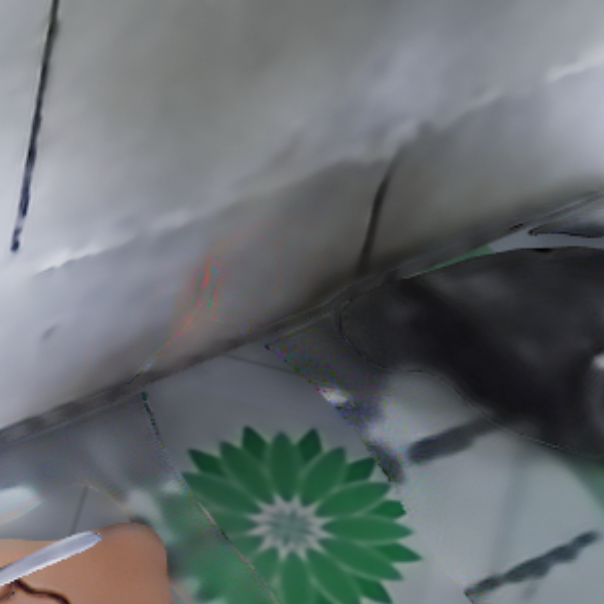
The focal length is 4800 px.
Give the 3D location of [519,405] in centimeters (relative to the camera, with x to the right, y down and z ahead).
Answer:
(10.3, 4.9, 227.0)

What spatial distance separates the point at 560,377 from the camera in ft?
7.458

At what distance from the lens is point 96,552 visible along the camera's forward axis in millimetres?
2174

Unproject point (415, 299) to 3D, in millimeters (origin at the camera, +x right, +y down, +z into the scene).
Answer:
(55, -1, 2300)

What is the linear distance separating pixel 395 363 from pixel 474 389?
0.040m

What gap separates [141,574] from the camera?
85.40 inches

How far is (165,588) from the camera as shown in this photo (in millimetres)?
2166

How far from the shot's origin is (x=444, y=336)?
7.512 ft

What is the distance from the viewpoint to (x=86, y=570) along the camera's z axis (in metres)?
2.166

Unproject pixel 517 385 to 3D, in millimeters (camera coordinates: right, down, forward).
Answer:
(102, 39, 2272)

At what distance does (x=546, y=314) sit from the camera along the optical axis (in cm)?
228.7

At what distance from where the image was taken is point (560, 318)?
7.501 ft

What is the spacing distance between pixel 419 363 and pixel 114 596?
217mm

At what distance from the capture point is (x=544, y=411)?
226.8 cm
